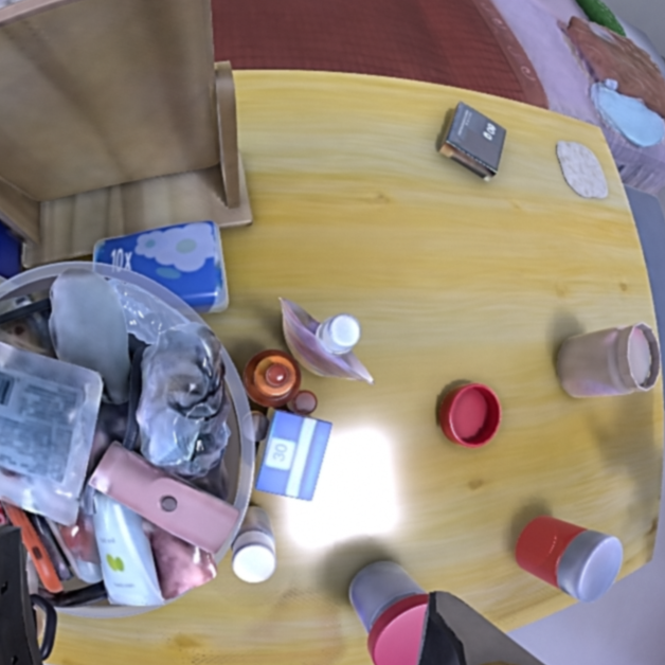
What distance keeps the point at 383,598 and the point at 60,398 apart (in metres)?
0.251

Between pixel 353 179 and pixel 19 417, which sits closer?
pixel 19 417

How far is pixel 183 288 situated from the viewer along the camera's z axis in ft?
0.894

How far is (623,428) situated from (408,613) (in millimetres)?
344

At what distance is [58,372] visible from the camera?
0.612 feet

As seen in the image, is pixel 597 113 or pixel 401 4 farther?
pixel 597 113

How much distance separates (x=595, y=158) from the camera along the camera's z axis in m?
0.444

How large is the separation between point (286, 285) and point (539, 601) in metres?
0.420

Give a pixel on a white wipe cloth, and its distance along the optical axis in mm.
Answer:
(577, 171), 427 mm

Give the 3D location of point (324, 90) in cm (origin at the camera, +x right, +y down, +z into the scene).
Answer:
(0.2, -24.9, 37.1)

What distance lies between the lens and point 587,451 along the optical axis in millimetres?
370

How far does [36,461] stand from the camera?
17.8 centimetres

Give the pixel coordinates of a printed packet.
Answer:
(34, 428)

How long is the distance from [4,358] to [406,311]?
301mm

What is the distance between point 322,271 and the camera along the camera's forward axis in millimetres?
336

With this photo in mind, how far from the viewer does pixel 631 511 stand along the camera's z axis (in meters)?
0.378

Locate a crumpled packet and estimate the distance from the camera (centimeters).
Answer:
(186,398), 19.7 centimeters

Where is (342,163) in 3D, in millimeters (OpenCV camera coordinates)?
(14, -156, 358)

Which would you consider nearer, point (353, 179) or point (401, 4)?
point (353, 179)

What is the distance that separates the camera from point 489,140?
1.243 feet

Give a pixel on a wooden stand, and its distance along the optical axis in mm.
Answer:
(42, 128), 175 mm
